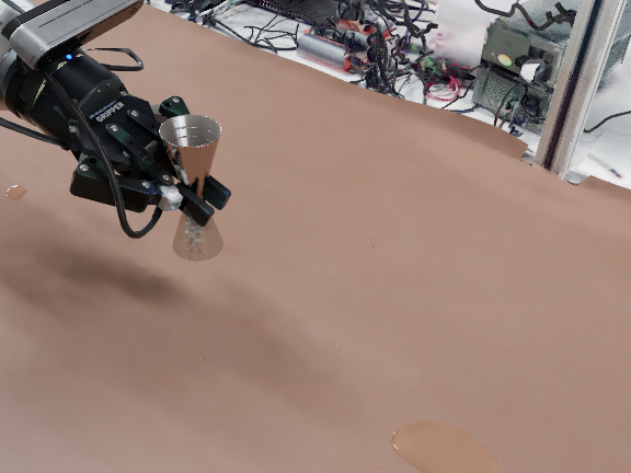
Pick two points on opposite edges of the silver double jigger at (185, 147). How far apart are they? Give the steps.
Physical span ≈ 5.3 cm
Endpoints: (179, 179), (193, 114)
Span in the image = √((193 − 179)² + (179 − 114)²) = 66 px
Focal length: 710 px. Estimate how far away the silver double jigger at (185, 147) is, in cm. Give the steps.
Distance from the camera = focal length × physical span / span in the image = 710 × 5.3 / 66 = 57.0 cm
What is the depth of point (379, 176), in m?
0.840
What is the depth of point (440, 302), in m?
0.691
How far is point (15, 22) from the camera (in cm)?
48.4
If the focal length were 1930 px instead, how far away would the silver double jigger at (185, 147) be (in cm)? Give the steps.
Distance from the camera = focal length × physical span / span in the image = 1930 × 5.3 / 66 = 155.0 cm
